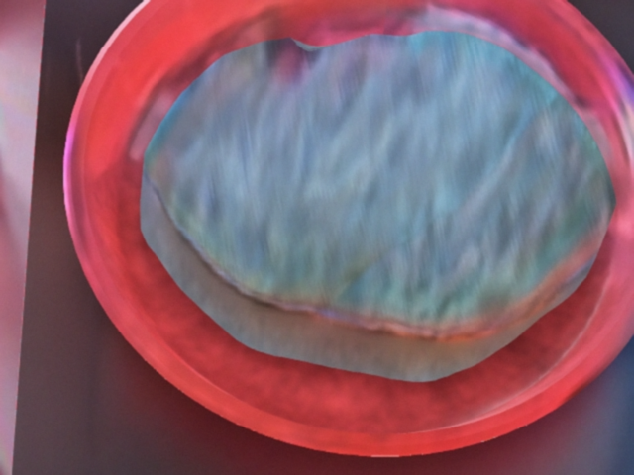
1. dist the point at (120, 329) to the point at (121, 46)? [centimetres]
12.3 centimetres
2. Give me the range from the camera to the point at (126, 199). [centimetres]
73.9 centimetres
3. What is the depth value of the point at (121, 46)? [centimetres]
73.4 centimetres
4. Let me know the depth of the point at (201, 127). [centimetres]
75.6 centimetres
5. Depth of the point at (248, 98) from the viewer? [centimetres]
76.3 centimetres
